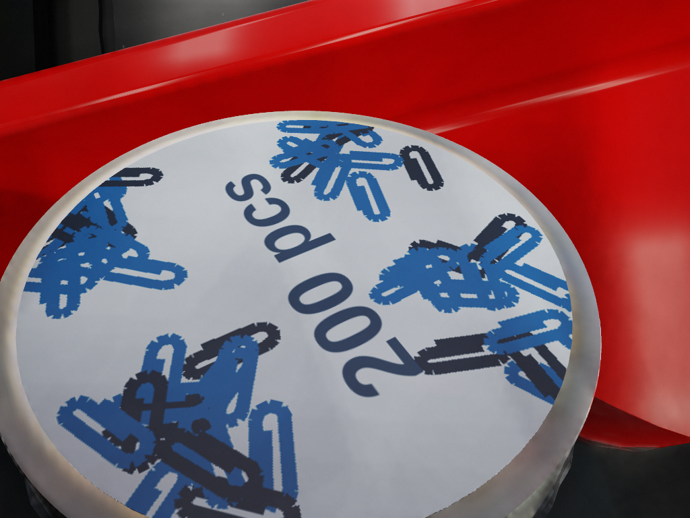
Camera-to-surface at (90, 52) range?
a: 12 cm
b: 23 cm
b
Say which is more distant from the camera: the surface at (6, 226) or the surface at (13, 496).
a: the surface at (6, 226)
b: the surface at (13, 496)
a
In this picture, how far from the camera is the surface at (167, 65)?
a: 14 cm
b: 2 cm
c: 7 cm
d: 3 cm
a
